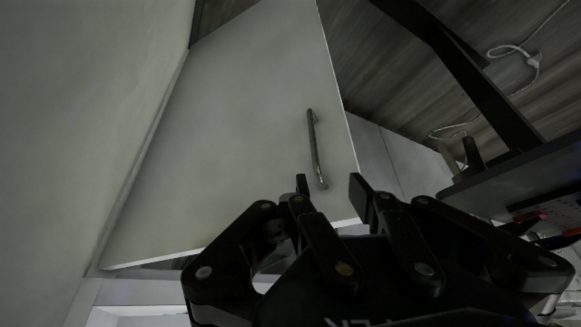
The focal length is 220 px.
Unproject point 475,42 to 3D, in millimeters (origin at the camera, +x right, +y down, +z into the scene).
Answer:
(754, -494, 901)

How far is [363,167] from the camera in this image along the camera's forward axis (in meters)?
0.869

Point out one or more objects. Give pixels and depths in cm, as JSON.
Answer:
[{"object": "power cord", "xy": [536, 55], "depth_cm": 92.9}]

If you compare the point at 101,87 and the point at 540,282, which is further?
the point at 101,87

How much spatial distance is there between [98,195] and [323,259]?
1.242ft

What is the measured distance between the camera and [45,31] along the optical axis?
144 mm

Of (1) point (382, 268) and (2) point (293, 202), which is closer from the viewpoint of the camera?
(1) point (382, 268)

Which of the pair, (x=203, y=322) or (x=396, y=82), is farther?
(x=396, y=82)

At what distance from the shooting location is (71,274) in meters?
0.301

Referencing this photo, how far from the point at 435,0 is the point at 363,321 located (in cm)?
106.2

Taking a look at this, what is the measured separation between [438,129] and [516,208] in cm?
110.1

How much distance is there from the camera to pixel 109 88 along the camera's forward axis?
25.8 cm

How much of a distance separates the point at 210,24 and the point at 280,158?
77.4cm

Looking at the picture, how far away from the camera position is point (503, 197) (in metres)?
0.355

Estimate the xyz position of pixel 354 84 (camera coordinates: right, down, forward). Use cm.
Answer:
(30.4, -37.2, 104.8)

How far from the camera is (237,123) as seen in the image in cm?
38.9

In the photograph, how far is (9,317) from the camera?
19.1cm

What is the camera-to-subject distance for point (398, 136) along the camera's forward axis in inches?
46.18
